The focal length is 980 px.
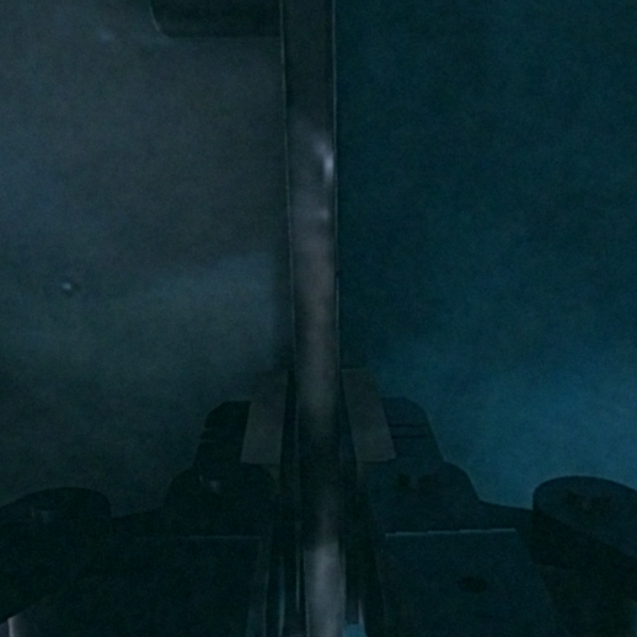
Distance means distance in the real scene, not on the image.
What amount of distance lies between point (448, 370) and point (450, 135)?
48mm

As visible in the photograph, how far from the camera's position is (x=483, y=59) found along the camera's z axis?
14.2 centimetres

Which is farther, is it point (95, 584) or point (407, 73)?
point (407, 73)

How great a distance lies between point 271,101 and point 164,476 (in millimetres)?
79

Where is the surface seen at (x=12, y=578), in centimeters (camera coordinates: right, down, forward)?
(-3.0, 2.5, 9.8)

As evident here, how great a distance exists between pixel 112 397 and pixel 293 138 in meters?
0.083

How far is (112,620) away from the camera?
0.266 feet

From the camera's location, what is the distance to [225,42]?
0.430 ft

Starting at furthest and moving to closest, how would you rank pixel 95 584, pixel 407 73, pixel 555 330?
pixel 555 330 > pixel 407 73 > pixel 95 584

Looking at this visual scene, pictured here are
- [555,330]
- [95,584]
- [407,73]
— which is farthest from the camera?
[555,330]

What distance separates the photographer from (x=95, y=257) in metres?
0.156

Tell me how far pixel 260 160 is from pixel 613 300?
0.217 feet

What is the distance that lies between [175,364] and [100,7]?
0.205ft

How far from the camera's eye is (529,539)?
0.368ft

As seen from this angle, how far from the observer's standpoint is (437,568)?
0.288ft

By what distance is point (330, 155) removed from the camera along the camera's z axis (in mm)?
106

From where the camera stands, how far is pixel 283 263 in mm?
152

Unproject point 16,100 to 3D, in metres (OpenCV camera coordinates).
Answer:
(-0.045, -0.032, 0.140)

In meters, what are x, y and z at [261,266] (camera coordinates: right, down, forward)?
(-0.009, -0.008, 0.153)

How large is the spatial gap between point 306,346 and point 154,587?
44mm

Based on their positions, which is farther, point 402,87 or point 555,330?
point 555,330

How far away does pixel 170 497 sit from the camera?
11.2 cm
